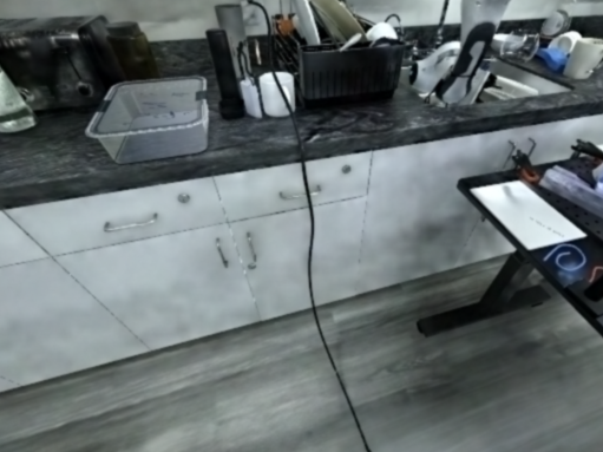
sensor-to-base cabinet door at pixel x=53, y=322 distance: 914 millimetres
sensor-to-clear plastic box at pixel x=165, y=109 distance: 626 millimetres
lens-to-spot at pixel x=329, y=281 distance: 1091 millimetres
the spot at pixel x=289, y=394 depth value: 1092 millimetres
